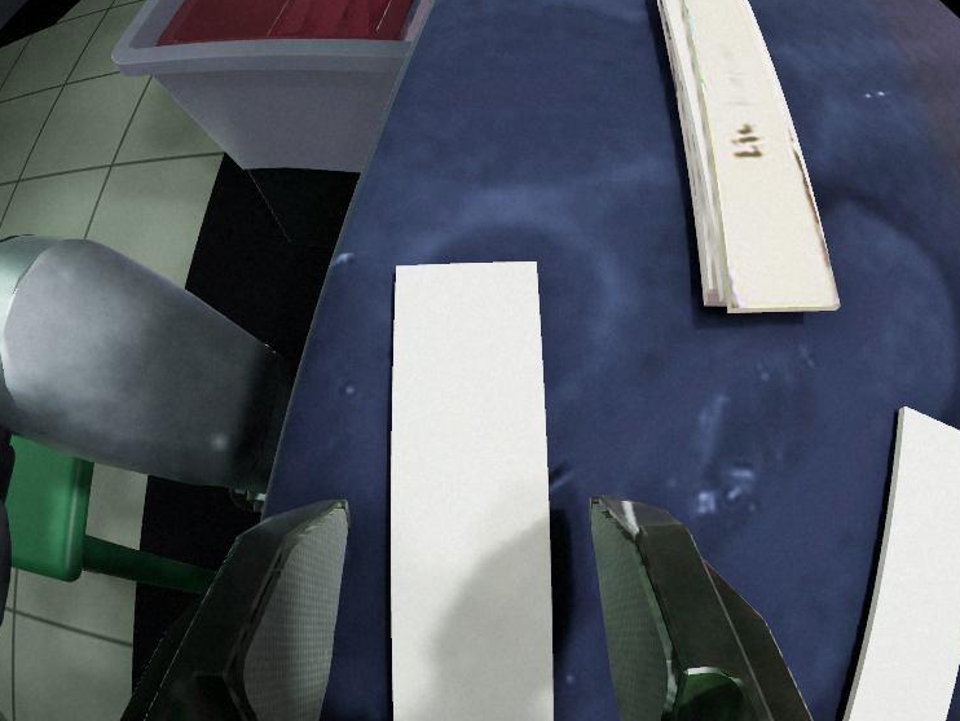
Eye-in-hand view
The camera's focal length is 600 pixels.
Hey, is the surface at 690,132 within 26 cm of your fingertips right now? -> yes
Q: lateral offset of the surface at 727,510 from the end effector's fingertips. In centimetres, please. Count right as positive. -> 5.3
Give the up/down error between the gripper's forward axis and the surface at 727,510, measured in the wrist camera view. In centimetres, please. Use signs: + is up. -> -0.7
From the tips of the fingers, how far is it to the surface at 471,500 (centimetres)? -> 0.9
